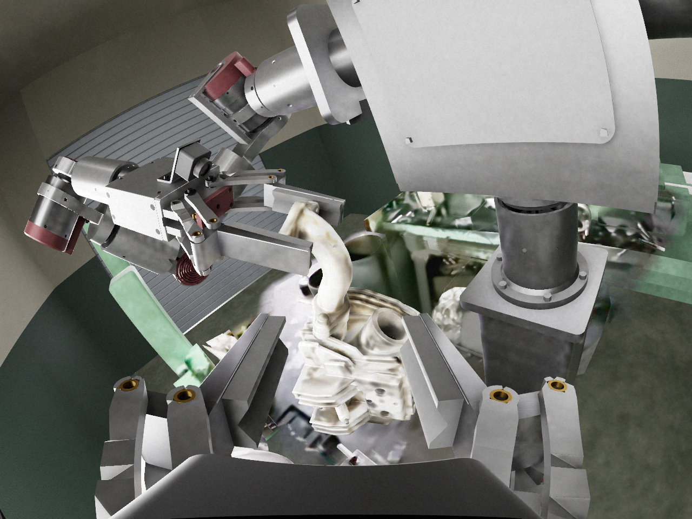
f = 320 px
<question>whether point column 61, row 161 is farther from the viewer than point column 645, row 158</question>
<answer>Yes.</answer>
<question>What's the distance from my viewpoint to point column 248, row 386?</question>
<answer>8.3 cm.</answer>
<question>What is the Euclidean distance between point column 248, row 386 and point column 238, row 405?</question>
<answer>0.7 cm.</answer>
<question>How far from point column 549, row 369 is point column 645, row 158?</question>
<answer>29.7 cm.</answer>
